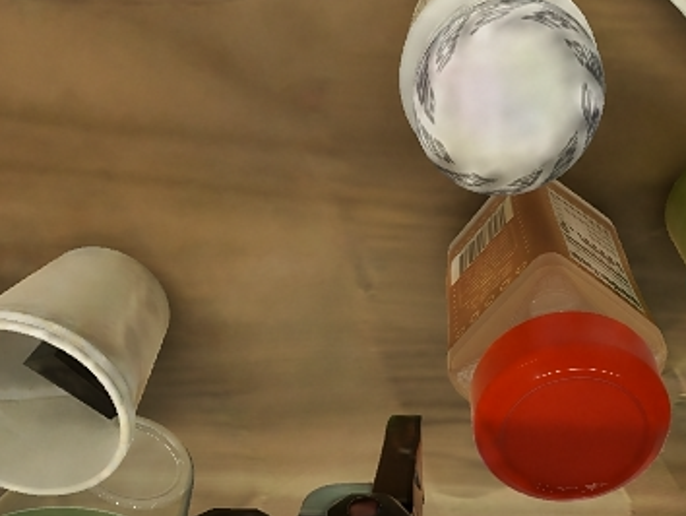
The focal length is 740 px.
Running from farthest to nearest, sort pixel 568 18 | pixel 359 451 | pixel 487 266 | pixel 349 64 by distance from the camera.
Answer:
pixel 359 451 > pixel 349 64 > pixel 487 266 > pixel 568 18

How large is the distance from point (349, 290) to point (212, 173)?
6.1 centimetres

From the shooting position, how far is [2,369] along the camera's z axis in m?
0.261

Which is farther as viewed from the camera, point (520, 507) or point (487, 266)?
point (520, 507)

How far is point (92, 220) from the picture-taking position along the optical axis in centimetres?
26.9

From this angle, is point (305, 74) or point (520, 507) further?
point (520, 507)

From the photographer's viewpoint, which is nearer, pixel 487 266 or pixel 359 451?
pixel 487 266

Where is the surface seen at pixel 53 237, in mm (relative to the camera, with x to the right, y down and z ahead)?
(-99, -6, 274)

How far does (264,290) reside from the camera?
27.3cm

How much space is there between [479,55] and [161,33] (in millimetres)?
124

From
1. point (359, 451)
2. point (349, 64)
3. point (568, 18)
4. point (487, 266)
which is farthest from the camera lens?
point (359, 451)

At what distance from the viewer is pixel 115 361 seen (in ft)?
0.746

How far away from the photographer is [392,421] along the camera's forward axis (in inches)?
5.92

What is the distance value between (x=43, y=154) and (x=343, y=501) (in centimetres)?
18.9

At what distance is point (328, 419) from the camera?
0.967ft

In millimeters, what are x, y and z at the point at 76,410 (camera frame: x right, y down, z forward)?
(-91, 53, 267)

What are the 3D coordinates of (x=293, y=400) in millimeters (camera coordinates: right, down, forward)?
(-19, 56, 293)

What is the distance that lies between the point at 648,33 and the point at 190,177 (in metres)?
0.152

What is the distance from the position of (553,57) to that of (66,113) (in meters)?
0.167

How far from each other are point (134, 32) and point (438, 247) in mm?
116

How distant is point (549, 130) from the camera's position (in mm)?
152

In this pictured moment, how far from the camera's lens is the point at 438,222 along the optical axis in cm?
25.3

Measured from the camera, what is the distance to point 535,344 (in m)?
0.153
